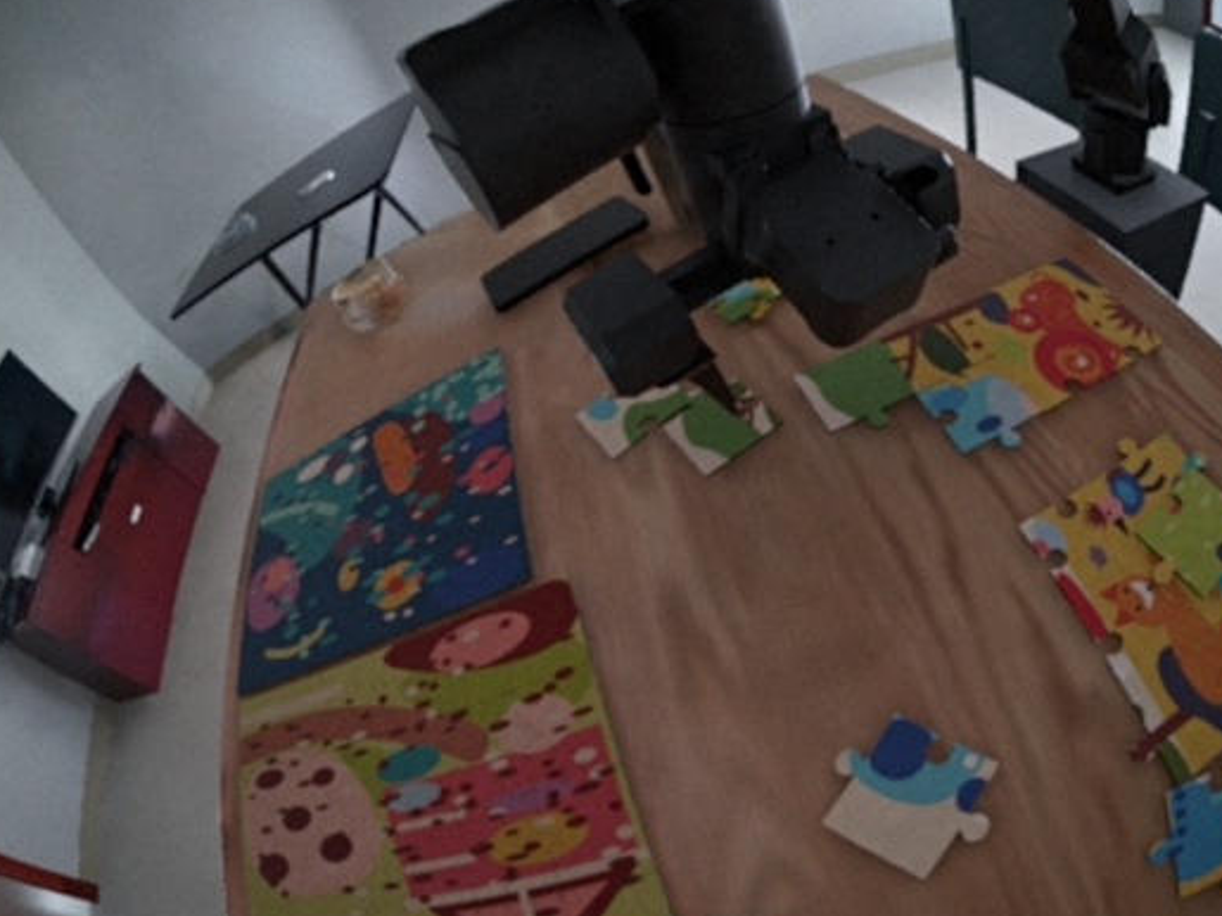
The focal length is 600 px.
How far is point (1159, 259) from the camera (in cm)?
39.6
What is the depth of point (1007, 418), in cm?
30.1
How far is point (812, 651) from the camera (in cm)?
26.6
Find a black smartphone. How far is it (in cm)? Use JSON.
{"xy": [570, 238], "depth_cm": 55.8}
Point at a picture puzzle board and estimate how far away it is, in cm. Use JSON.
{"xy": [430, 471], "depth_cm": 42.6}
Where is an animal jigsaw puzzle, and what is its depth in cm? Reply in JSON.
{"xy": [1187, 689], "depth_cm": 18.3}
